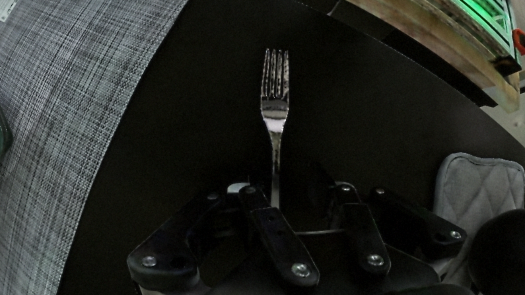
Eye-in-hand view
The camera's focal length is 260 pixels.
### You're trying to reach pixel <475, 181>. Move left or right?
right

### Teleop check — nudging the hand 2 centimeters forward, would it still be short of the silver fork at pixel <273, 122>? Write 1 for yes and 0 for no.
1

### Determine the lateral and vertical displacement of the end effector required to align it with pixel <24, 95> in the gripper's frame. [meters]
left: 0.251 / up: 0.056

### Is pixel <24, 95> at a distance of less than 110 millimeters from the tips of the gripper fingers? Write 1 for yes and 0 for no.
0

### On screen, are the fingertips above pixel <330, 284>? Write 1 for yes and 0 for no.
1

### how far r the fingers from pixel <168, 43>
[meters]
0.147

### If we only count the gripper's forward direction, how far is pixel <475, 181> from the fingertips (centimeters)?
0.9

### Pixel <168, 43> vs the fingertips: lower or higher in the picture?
higher

